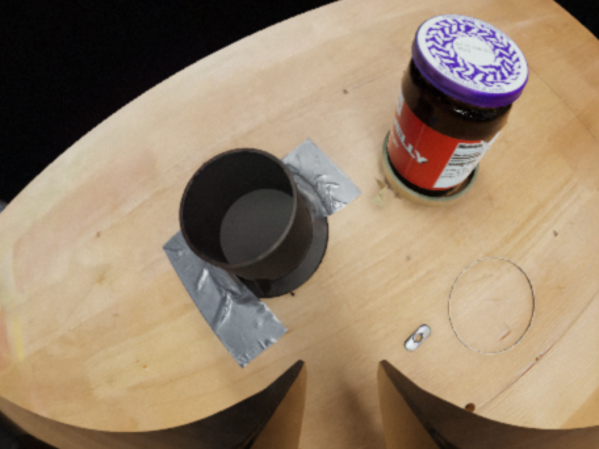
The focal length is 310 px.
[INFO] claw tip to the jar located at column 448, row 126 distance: 12.7 cm
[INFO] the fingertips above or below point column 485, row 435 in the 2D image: above
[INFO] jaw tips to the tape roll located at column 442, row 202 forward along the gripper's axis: 13.6 cm
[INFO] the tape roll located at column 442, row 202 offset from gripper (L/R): right: 7.8 cm
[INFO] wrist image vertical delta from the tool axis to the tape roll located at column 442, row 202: up: 0.2 cm
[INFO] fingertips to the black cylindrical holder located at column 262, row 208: 16.3 cm
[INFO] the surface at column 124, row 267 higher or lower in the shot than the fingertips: higher
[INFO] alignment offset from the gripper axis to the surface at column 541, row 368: right: 16.7 cm and down: 10.5 cm
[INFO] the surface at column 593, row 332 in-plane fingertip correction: right: 23.0 cm and down: 9.1 cm
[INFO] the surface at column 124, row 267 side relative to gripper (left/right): left
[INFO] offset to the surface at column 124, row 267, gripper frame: left: 20.1 cm, down: 5.4 cm and forward: 11.2 cm
